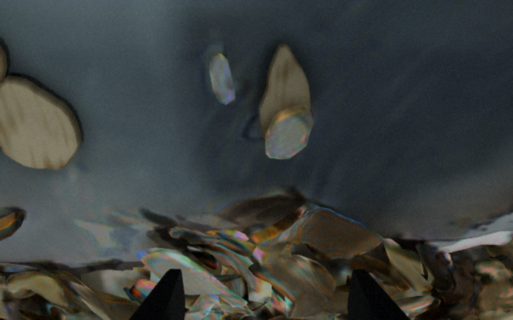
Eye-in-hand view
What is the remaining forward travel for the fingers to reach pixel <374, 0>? 5.1 centimetres.
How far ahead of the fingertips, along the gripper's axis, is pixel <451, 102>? 5.8 centimetres.
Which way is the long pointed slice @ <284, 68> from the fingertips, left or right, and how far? Right: 0.6 centimetres.
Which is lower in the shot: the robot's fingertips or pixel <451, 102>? The robot's fingertips.
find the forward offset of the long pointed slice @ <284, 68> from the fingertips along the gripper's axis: 4.9 centimetres.
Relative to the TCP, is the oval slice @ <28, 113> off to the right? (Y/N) N.
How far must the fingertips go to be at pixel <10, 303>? 14.8 centimetres.
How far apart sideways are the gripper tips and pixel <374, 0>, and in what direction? Right: 3.0 centimetres.
